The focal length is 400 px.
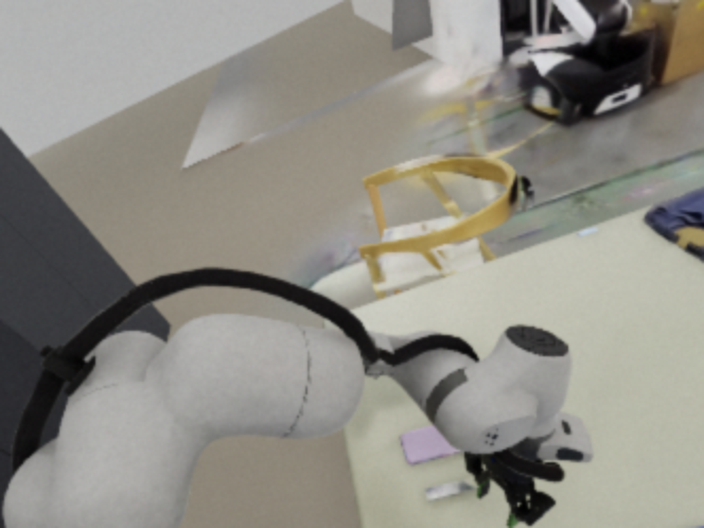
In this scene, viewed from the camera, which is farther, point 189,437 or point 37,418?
point 37,418

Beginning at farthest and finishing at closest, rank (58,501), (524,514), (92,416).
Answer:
(524,514), (92,416), (58,501)

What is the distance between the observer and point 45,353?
1.008 feet

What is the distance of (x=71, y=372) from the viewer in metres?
0.31

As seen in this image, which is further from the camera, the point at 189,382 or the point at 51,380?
the point at 51,380

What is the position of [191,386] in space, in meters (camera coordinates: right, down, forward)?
(-0.131, 0.104, 0.287)

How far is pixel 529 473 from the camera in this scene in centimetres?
51.1

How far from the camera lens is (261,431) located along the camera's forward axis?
323 mm

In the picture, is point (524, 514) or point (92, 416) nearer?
point (92, 416)

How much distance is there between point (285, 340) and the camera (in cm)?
33.9

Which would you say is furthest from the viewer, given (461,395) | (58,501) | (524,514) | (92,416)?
(524,514)

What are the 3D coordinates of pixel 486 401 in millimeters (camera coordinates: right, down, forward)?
(140, 170, 463)

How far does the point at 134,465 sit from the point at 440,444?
2.463ft

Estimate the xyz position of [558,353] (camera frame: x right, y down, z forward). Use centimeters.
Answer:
(22.1, 11.8, 48.9)

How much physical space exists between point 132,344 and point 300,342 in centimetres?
16.9

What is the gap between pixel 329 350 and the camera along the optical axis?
36.2 centimetres

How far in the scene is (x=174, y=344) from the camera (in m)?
0.31

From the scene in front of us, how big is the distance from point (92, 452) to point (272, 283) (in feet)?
0.66

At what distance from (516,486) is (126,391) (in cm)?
56.3

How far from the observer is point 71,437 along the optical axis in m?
0.26

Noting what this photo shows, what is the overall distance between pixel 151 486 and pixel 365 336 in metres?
0.25

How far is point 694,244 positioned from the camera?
1103mm

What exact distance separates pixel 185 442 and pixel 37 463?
6.50 inches
